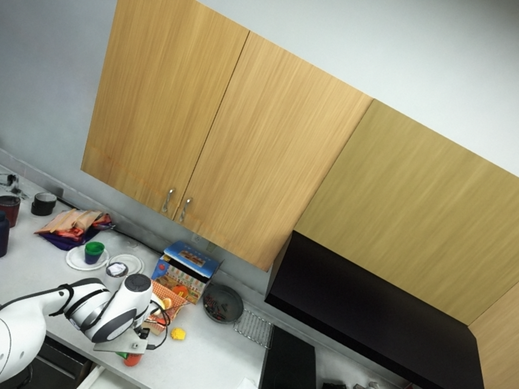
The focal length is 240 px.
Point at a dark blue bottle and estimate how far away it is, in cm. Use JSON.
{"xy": [1, 233], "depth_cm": 99.3}
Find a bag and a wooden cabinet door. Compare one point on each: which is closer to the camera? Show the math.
Bag: pixel (67, 223), depth ≈ 129.3 cm
Wooden cabinet door: pixel (193, 52), depth ≈ 80.6 cm
Compare the depths: 80.6 < 129.3
Closer: wooden cabinet door
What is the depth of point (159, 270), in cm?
127.3
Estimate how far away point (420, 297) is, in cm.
92.3
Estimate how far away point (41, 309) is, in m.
0.49
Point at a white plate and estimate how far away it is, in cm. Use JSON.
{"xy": [78, 260], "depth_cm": 120.3}
